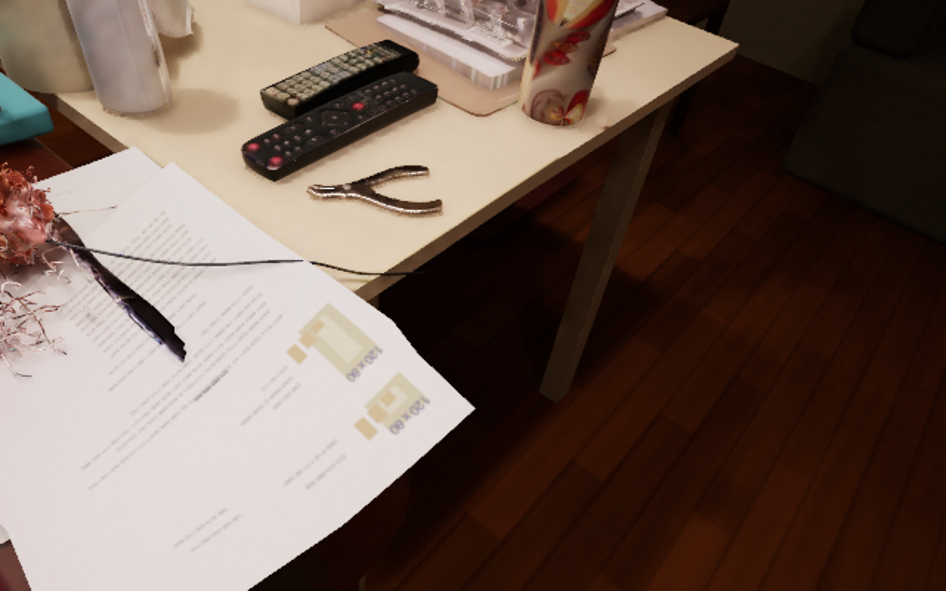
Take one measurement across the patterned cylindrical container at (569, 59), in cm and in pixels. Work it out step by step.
Real span ≈ 6.9 cm
Edge pixels: (527, 50), (599, 66)
Apparent span = √((599 - 527)² + (66 - 50)²) = 74 px
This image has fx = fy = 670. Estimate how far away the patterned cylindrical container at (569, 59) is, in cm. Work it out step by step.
Distance from the camera = focal length · real span / apparent span = 670 · 6.9 / 74 = 62.5 cm
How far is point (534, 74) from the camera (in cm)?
63.9
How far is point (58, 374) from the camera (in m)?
0.359
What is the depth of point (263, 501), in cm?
32.2
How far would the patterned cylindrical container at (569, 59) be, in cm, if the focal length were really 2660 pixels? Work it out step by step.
Distance from the camera = focal length · real span / apparent span = 2660 · 6.9 / 74 = 248.0 cm
